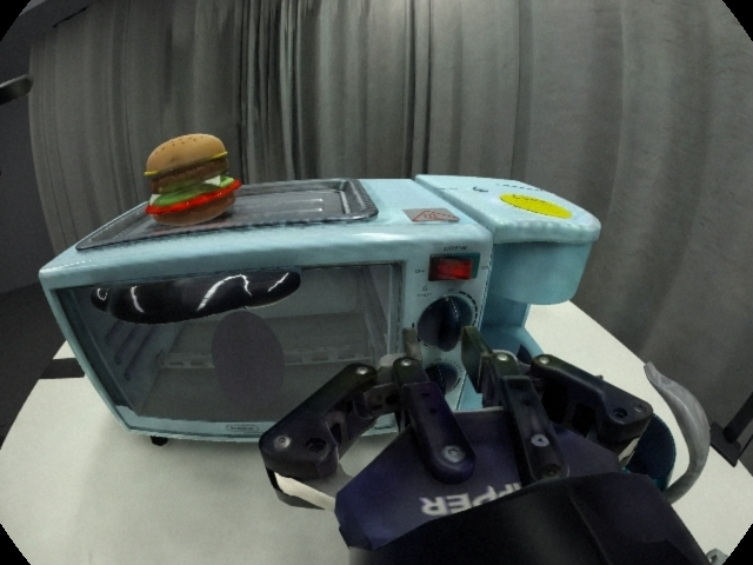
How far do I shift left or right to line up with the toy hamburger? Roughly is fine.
16cm to the left.

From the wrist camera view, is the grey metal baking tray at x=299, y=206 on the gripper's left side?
Yes.

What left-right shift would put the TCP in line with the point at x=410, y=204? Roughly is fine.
1cm to the left.

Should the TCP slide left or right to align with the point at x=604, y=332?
Right.

